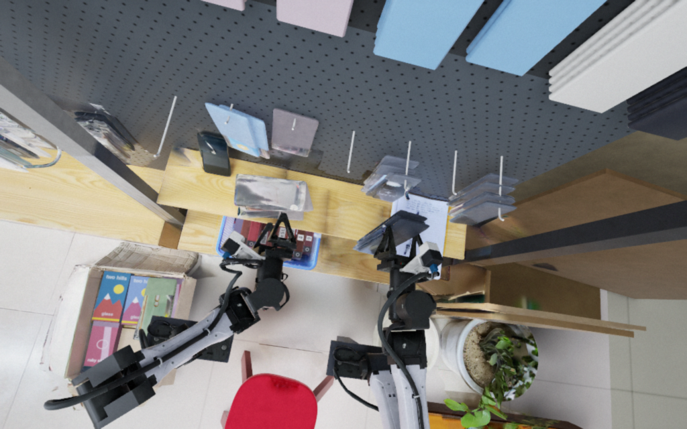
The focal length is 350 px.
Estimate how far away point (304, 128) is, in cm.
76.9
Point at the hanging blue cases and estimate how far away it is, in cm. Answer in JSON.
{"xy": [252, 131], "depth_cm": 79.2}
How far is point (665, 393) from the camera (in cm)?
162.9
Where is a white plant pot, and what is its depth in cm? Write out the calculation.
Position in the image: (485, 354)
Opposite edges: (457, 374), (537, 367)
Span in the image = sqrt((537 - 457)^2 + (374 - 367)^2) = 80 px
Real span ≈ 30.9 cm
Depth = focal length * real span / span in the image = 350 * 30.9 / 80 = 135.2 cm
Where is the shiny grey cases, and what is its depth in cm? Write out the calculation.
Position in the image: (261, 197)
Opposite edges: (234, 195), (310, 198)
Span in the image = sqrt((310 - 234)^2 + (198 - 195)^2) = 76 px
Real span ≈ 21.2 cm
Depth = focal length * real span / span in the image = 350 * 21.2 / 76 = 97.6 cm
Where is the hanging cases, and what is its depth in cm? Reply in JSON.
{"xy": [482, 191], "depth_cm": 80.2}
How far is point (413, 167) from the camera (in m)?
0.799
